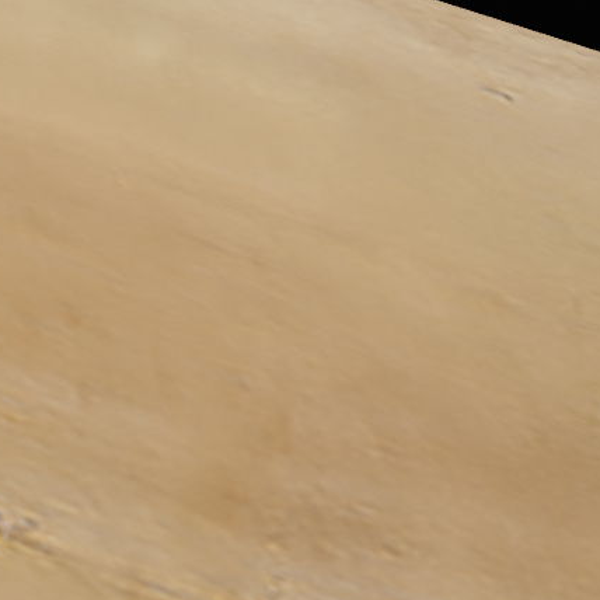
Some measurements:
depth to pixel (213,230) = 247 millimeters
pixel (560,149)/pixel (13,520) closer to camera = pixel (13,520)
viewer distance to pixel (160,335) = 230 millimeters
